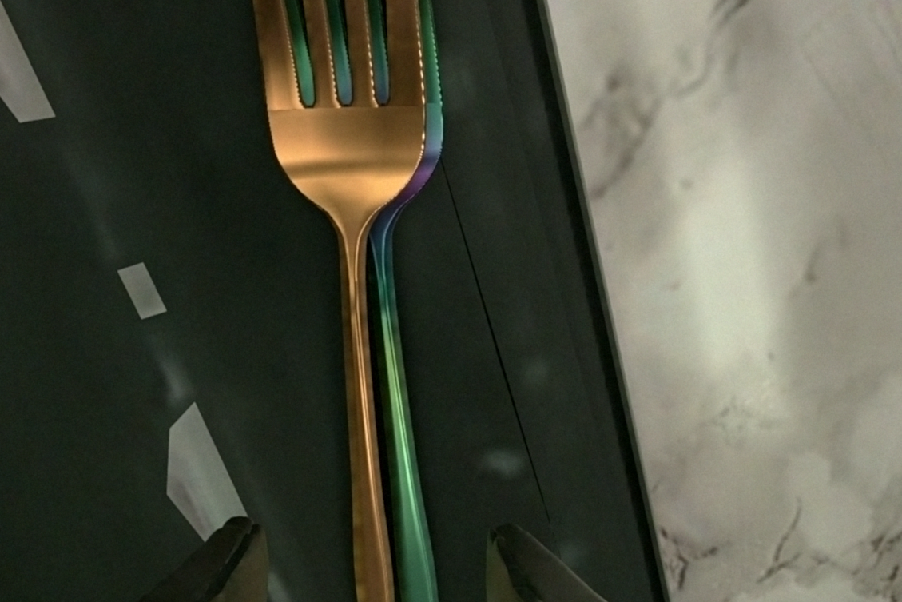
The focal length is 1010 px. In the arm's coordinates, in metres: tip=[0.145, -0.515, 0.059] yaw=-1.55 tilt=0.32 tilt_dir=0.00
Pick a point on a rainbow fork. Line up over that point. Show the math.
Rainbow fork: pixel (389, 348)
Spot straight below the gripper: (376, 345)
Error right in the image ≈ 0.003 m
Error up in the image ≈ 0.004 m
Image right, in the arm's axes = (cos(yaw), sin(yaw)) = (cos(-1.55), sin(-1.55)) = (0.021, -1.000)
Image up, in the arm's axes = (-sin(yaw), cos(yaw)) = (1.000, 0.021)
Move = error right × image right + error up × image up = 0.003 × (0.021, -1.000) + 0.004 × (1.000, 0.021) = (0.004, -0.003) m
Target = tip + move = (0.145, -0.515) + (0.004, -0.003) = (0.149, -0.518) m
Distance to move = √(0.004² + (-0.003)²) = 0.005 m
Lined up to begin with (within 0.02 m)? 0.005 < 0.02, so yes
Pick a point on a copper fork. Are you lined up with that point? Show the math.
Copper fork: pixel (327, 169)
Spot straight below the gripper: (376, 345)
Error right in the image ≈ -0.007 m
Error up in the image ≈ 0.035 m
Image right, in the arm's axes = (cos(yaw), sin(yaw)) = (cos(-1.55), sin(-1.55)) = (0.021, -1.000)
Image up, in the arm's axes = (-sin(yaw), cos(yaw)) = (1.000, 0.021)
Move = error right × image right + error up × image up = -0.007 × (0.021, -1.000) + 0.035 × (1.000, 0.021) = (0.035, 0.008) m
Target = tip + move = (0.145, -0.515) + (0.035, 0.008) = (0.180, -0.507) m
Distance to move = √(0.035² + 0.008²) = 0.036 m
Lined up (within 0.02 m)? 0.036 ≥ 0.02, so no
